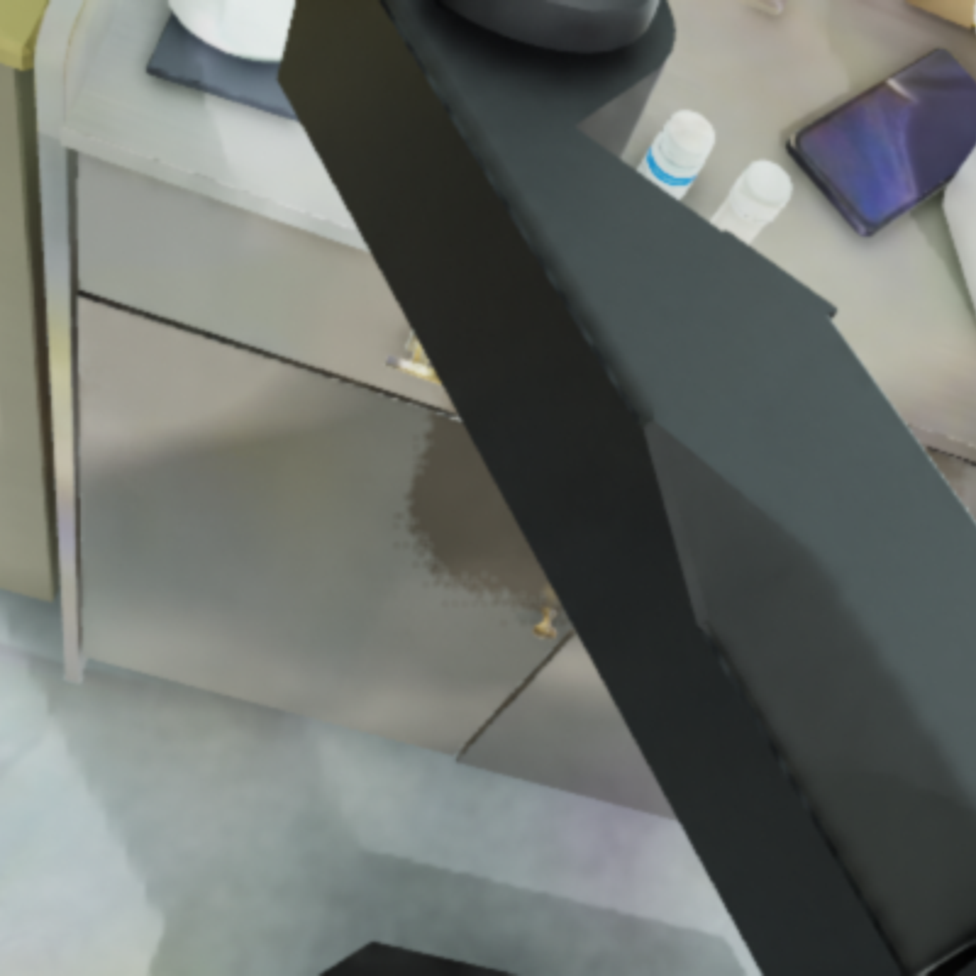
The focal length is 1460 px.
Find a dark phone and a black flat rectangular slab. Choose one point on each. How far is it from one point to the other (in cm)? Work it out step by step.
Dark phone: at (843, 157), depth ≈ 84.9 cm
Black flat rectangular slab: at (167, 59), depth ≈ 71.9 cm
Gap in the image plane ≈ 34.8 cm
Depth gap = 84.9 − 71.9 = 13.0 cm
Total distance = √(gap in the image plane² + depth gap²) = √(34.8² + 13.0²) = 37.1 cm
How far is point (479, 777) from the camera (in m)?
1.638
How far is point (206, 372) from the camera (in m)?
0.887
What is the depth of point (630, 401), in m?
0.327
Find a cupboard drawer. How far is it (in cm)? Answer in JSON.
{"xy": [250, 254], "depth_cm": 77.0}
